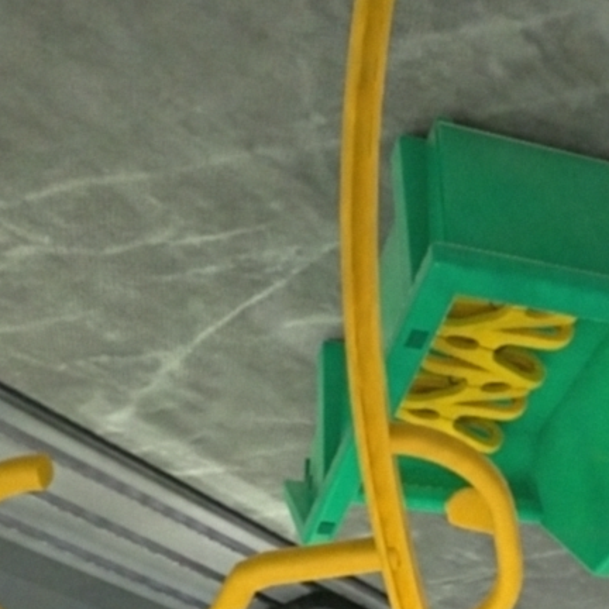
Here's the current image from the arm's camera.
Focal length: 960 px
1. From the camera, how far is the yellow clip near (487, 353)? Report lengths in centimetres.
35.4 cm
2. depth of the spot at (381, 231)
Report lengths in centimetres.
33.3 cm
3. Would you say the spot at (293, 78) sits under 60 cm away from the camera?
Yep
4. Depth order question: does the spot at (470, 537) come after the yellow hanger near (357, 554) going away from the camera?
Yep
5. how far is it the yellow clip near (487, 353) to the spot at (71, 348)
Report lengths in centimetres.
15.6 cm
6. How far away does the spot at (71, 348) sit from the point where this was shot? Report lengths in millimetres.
381 mm
